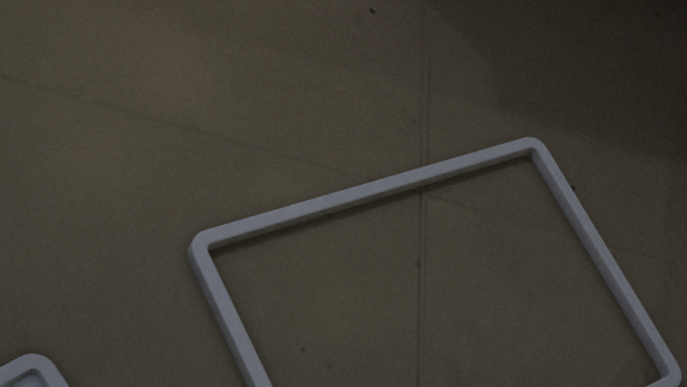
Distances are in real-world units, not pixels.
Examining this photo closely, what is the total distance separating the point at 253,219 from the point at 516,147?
0.397 m

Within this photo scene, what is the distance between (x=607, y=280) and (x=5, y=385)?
74.5 centimetres

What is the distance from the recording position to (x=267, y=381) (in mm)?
1111

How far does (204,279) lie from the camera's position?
1.143 m

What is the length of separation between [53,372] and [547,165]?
0.693m

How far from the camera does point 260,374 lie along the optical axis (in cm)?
111.2

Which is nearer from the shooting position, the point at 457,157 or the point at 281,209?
the point at 281,209

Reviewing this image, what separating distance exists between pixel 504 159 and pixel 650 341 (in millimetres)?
289

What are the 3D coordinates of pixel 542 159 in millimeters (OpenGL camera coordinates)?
(259, 44, -1425)

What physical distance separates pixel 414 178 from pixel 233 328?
31.8 centimetres

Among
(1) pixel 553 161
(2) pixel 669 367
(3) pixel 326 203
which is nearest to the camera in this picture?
(3) pixel 326 203

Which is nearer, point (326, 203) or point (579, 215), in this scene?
point (326, 203)

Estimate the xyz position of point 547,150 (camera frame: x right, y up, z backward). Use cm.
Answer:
(26.6, 5.6, -143.2)

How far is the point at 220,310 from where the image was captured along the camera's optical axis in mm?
1131

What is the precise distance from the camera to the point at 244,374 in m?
1.119

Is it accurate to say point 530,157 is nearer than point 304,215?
No

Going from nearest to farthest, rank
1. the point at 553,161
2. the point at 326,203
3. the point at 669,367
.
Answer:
the point at 326,203 < the point at 669,367 < the point at 553,161

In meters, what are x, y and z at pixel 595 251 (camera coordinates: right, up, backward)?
(0.319, -0.073, -1.386)

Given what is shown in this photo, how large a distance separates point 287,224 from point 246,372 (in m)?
0.191

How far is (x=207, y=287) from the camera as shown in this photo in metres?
1.141

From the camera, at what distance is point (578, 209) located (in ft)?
4.602

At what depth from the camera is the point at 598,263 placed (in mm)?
1386

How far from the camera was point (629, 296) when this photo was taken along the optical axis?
1363 mm
